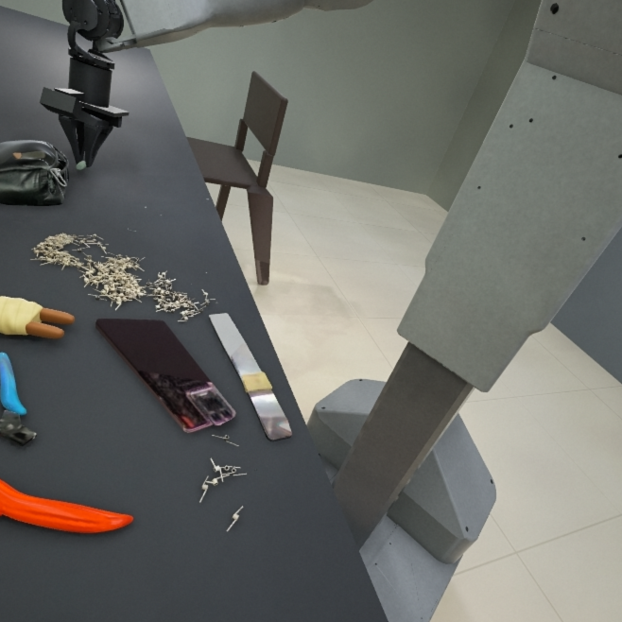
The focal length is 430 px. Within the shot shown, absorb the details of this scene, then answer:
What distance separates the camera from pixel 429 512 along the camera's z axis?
94.6 cm

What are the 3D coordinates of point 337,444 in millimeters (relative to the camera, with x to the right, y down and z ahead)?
(69, 339, 1069)

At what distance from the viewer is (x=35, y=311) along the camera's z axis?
416 mm

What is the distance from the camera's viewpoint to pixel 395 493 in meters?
0.799

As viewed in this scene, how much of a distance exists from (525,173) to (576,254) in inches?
4.44

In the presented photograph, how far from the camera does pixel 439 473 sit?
940mm

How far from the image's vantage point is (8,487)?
0.294 meters

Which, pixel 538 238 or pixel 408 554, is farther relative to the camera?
pixel 408 554

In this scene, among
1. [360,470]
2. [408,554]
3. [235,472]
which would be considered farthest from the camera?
[408,554]

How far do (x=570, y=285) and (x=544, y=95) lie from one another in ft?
0.711

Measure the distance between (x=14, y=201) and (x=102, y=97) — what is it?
8.59 inches

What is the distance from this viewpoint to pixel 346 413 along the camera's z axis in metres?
1.051

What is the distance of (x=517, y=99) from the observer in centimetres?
48.5

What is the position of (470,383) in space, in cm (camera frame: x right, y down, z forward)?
(23.5, 10.7, 61.8)

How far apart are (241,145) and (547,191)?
79.68 inches

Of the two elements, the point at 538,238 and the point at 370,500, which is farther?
the point at 370,500

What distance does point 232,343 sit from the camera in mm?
487
